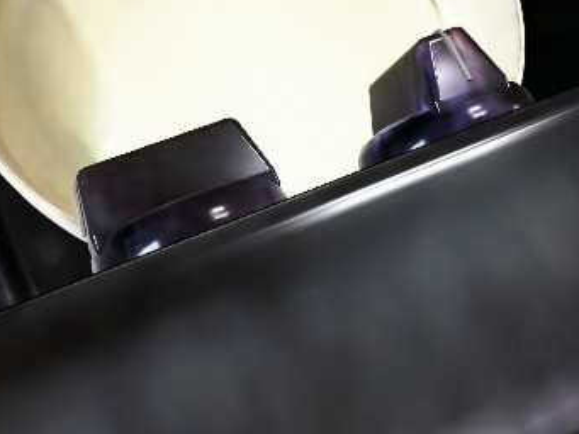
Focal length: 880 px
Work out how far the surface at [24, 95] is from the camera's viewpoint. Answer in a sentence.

The estimated depth of the surface at [24, 95] from the camera is 449 millimetres.

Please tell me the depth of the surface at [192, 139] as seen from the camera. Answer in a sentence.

The distance from the camera to the surface at [192, 139] is 215 millimetres.

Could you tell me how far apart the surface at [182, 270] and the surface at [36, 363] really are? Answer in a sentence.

As the crow flies, the surface at [182, 270] to the surface at [36, 363] is 26 millimetres.

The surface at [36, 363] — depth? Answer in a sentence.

The surface at [36, 363] is at a depth of 136 millimetres.

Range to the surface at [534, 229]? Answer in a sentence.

The picture puts the surface at [534, 229] at a depth of 157 millimetres.

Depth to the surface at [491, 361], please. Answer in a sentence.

In this image, the depth of the surface at [491, 361] is roughly 148 millimetres.

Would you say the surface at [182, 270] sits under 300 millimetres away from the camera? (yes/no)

Yes

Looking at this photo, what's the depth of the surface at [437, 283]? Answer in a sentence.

The surface at [437, 283] appears at a camera distance of 150 millimetres.

